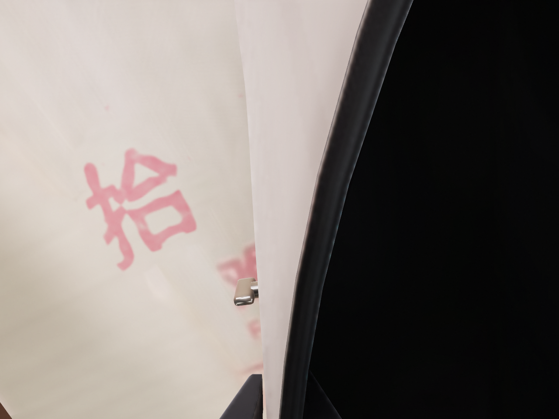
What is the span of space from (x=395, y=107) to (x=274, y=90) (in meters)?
0.110

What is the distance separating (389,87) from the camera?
0.159m

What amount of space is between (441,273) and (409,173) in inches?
2.01

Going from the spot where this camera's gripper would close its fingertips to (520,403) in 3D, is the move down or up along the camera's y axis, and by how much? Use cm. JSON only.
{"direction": "down", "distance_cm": 3.2}

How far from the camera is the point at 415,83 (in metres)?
0.158

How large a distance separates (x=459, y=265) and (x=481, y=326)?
0.121ft

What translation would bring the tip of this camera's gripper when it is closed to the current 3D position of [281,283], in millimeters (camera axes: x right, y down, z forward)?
(0, -37, -49)

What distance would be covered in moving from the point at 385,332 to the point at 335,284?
36mm

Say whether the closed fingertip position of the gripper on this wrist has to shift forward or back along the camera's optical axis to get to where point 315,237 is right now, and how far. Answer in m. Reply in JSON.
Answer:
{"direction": "back", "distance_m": 0.063}

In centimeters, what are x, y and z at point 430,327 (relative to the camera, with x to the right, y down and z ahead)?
(7.4, 5.7, 19.4)

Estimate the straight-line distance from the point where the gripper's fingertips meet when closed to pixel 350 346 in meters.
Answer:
0.102

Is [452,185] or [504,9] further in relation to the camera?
[452,185]

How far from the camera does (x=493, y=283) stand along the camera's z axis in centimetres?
18.7

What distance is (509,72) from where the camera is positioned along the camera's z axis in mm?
144

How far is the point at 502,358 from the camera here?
182mm

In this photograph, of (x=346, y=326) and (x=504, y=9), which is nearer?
(x=504, y=9)

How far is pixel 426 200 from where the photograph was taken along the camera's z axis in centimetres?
17.4

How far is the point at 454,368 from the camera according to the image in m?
0.201

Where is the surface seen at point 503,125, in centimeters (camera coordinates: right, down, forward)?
(8.7, -3.3, 15.5)

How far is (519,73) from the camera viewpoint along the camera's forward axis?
0.136 m

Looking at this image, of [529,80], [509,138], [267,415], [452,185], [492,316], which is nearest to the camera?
[267,415]

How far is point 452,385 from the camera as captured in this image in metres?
0.204

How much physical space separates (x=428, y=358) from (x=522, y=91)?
13.2 cm

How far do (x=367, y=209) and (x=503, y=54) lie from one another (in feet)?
0.255

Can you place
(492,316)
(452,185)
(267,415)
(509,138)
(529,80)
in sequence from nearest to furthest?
(267,415) < (529,80) < (509,138) < (452,185) < (492,316)

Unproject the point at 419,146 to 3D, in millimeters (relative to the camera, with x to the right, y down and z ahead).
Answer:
(59, -26, 166)

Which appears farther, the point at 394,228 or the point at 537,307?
the point at 394,228
